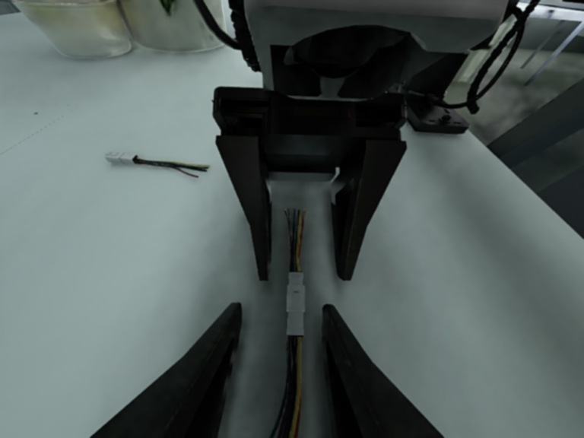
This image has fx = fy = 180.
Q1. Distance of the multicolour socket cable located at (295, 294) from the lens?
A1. 10.6cm

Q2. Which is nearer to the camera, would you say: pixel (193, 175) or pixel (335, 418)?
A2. pixel (335, 418)

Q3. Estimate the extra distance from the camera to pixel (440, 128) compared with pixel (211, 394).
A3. 17.2cm

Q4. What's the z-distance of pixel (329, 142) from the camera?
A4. 9.2cm

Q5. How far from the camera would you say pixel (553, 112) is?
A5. 20.2cm

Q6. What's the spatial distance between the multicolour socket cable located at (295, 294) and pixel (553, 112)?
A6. 35.4cm

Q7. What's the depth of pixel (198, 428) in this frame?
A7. 6.3cm

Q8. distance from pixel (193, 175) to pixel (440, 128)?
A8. 31.7cm

